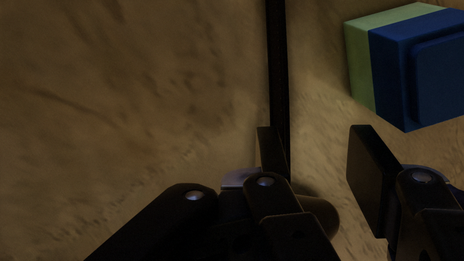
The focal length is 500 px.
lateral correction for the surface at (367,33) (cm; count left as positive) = -1.9
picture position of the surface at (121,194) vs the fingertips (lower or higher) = lower
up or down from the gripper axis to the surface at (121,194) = down
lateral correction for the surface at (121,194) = left
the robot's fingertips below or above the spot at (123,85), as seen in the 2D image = below
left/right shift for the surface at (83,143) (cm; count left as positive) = 8.1
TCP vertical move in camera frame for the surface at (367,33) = up
